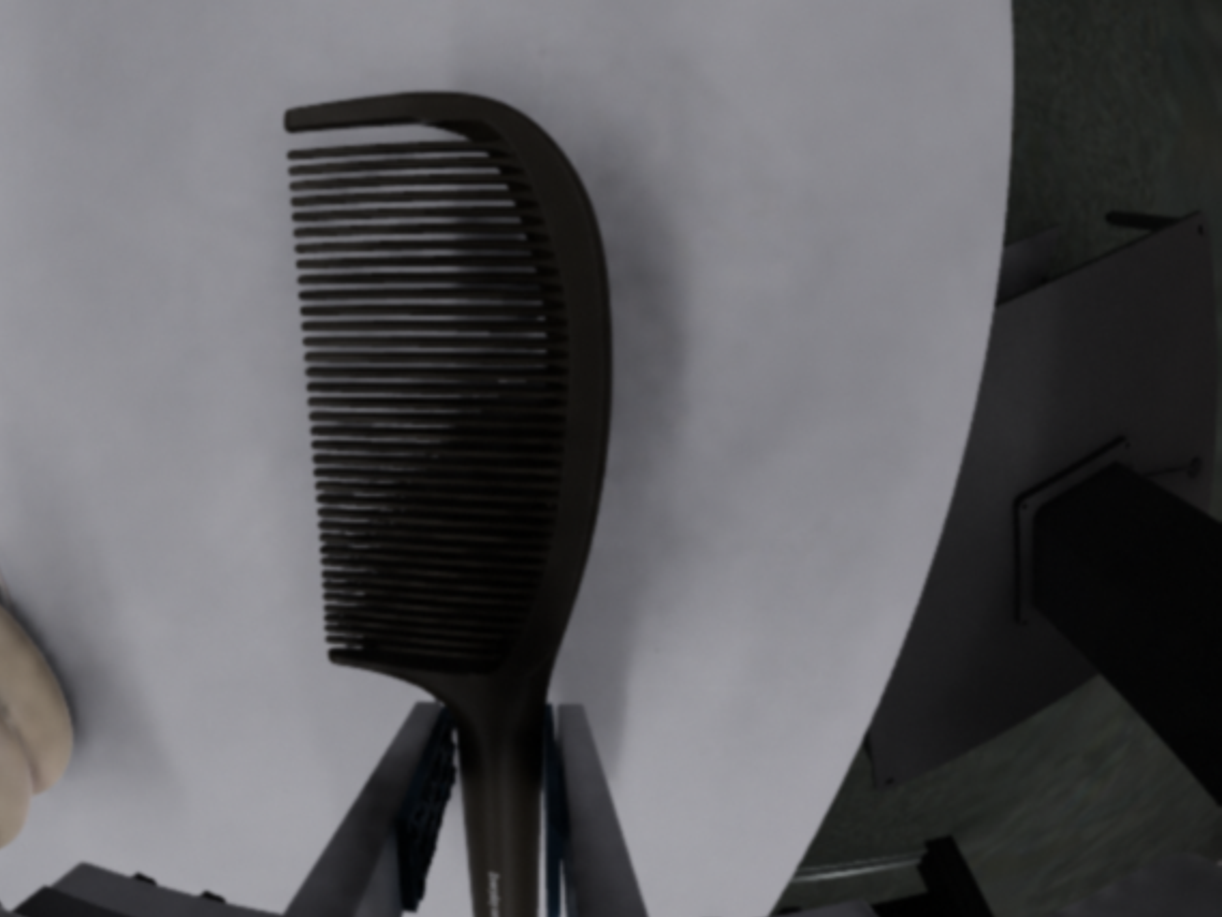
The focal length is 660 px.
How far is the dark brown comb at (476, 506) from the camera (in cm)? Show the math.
True span ≈ 4.6 cm
Endpoints: (339, 518), (601, 497)
Apparent span = √((601 - 339)² + (518 - 497)²) = 263 px
Depth = focal length × true span / apparent span = 660 × 4.6 / 263 = 11.5 cm
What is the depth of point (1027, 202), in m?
0.710
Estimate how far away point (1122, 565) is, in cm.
39.4
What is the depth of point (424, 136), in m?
0.134
